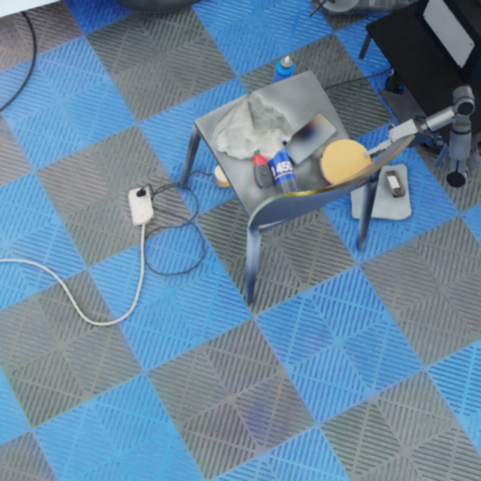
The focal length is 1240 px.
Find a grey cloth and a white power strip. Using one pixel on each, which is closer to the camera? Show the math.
Grey cloth: pixel (232, 132), depth ≈ 370.9 cm
White power strip: pixel (143, 201), depth ≈ 412.3 cm
Comparison: 370.9 < 412.3
Answer: grey cloth
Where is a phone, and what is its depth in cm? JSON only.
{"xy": [308, 139], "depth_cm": 374.8}
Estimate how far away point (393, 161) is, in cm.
422.1
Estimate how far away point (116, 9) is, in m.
4.450
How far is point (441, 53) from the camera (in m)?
4.010
